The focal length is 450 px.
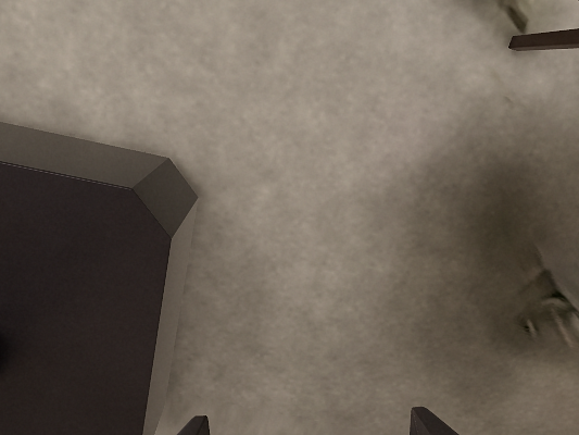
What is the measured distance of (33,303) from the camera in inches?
26.48

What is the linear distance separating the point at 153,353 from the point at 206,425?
25.80 inches

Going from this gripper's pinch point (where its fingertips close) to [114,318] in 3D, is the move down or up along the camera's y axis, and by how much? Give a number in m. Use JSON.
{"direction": "down", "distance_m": 0.101}

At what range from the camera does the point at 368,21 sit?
2.575ft

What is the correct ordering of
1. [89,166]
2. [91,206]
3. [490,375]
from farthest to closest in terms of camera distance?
[490,375], [89,166], [91,206]

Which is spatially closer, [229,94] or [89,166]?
[89,166]

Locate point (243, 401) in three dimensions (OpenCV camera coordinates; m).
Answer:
(-0.105, 0.422, 1.044)

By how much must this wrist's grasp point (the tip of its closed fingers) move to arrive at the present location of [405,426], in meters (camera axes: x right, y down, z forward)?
(0.271, 0.448, 0.970)

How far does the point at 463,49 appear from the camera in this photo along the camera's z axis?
800mm

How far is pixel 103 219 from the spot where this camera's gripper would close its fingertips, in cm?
59.2

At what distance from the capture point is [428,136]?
2.788 feet

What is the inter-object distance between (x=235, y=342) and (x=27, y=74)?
65.2 cm

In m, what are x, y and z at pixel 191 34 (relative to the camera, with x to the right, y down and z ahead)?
(-0.169, -0.317, 0.791)

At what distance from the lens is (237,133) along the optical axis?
0.846 meters

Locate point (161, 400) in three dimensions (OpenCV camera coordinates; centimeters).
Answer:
(-25.6, 36.6, 91.3)

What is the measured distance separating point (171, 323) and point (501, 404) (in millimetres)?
785

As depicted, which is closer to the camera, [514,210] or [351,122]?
[351,122]

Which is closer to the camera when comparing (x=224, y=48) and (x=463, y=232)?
(x=224, y=48)

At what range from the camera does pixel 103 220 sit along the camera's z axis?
632mm

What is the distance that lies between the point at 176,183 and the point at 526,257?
0.714 meters

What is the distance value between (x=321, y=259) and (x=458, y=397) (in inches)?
18.92

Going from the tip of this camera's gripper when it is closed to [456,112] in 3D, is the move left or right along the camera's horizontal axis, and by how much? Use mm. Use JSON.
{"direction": "right", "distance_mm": 305}

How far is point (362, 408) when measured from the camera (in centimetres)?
105.3

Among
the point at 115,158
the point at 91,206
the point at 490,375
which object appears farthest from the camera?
the point at 490,375

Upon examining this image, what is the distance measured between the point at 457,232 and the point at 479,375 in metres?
0.361

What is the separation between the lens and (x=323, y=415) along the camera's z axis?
105.9cm

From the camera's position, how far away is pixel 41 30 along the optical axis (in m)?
0.788
